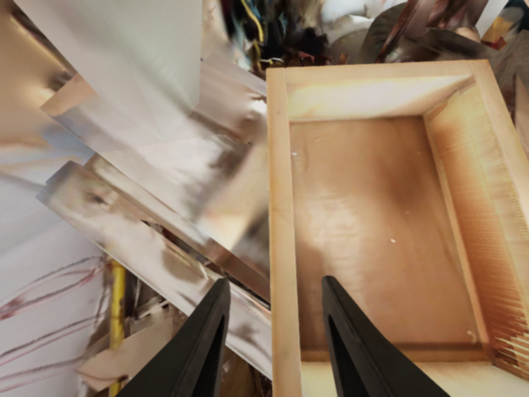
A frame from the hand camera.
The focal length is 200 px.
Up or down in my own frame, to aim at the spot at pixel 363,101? Shift up, then it points at the spot at pixel 363,101.
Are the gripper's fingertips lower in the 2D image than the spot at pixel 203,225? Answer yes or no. Yes.
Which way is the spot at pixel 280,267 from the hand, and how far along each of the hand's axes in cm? 0.3 centimeters to the right, 0.2 centimeters up and 0.9 centimeters forward in the gripper frame.
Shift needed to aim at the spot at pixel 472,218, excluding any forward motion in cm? Just 13.4 centimeters to the right and 0.6 centimeters up.
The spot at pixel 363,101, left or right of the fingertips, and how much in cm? It's 6.9 centimeters to the right.
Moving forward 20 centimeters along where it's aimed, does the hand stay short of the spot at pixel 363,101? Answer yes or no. No.
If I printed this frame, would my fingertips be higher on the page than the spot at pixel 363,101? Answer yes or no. No.
